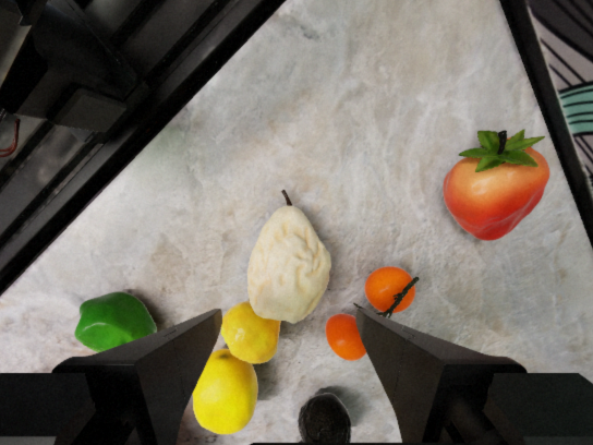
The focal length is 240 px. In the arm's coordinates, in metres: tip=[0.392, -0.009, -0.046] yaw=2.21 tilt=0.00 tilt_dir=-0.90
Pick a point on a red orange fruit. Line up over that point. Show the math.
Red orange fruit: at (487, 203)
Spot straight below the gripper: (289, 302)
Error right in the image ≈ 0.134 m
Error up in the image ≈ 0.064 m
Image right, in the arm's axes = (cos(yaw), sin(yaw)) = (cos(2.21), sin(2.21)) = (-0.597, 0.803)
Image up, in the arm's axes = (-sin(yaw), cos(yaw)) = (-0.803, -0.597)
Move = error right * image right + error up * image up = 0.134 * (-0.597, 0.803) + 0.064 * (-0.803, -0.597) = (-0.131, 0.069) m
Goal = tip + move = (0.392, -0.009) + (-0.131, 0.069) = (0.261, 0.060) m
Distance to move = sqrt((-0.131)^2 + 0.069^2) = 0.148 m
Lined up to begin with (within 0.02 m)? 0.148 >= 0.02, so no
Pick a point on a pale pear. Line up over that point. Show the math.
Pale pear: at (291, 244)
Spot straight below the gripper: (289, 302)
Error right in the image ≈ 0.001 m
Error up in the image ≈ 0.034 m
Image right, in the arm's axes = (cos(yaw), sin(yaw)) = (cos(2.21), sin(2.21)) = (-0.597, 0.803)
Image up, in the arm's axes = (-sin(yaw), cos(yaw)) = (-0.803, -0.597)
Move = error right * image right + error up * image up = 0.001 * (-0.597, 0.803) + 0.034 * (-0.803, -0.597) = (-0.028, -0.019) m
Goal = tip + move = (0.392, -0.009) + (-0.028, -0.019) = (0.364, -0.028) m
Distance to move = sqrt((-0.028)^2 + (-0.019)^2) = 0.034 m
Lined up to begin with (within 0.02 m)? 0.034 >= 0.02, so no
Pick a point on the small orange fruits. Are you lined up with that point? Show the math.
Small orange fruits: at (392, 288)
Spot straight below the gripper: (289, 302)
Error right in the image ≈ 0.088 m
Error up in the image ≈ -0.011 m (measured parallel to the ground, though from here the point appears above the landing spot)
Image right, in the arm's axes = (cos(yaw), sin(yaw)) = (cos(2.21), sin(2.21)) = (-0.597, 0.803)
Image up, in the arm's axes = (-sin(yaw), cos(yaw)) = (-0.803, -0.597)
Move = error right * image right + error up * image up = 0.088 * (-0.597, 0.803) + (-0.011) * (-0.803, -0.597) = (-0.044, 0.077) m
Goal = tip + move = (0.392, -0.009) + (-0.044, 0.077) = (0.348, 0.068) m
Distance to move = sqrt((-0.044)^2 + 0.077^2) = 0.089 m
Lined up (within 0.02 m)? 0.089 >= 0.02, so no
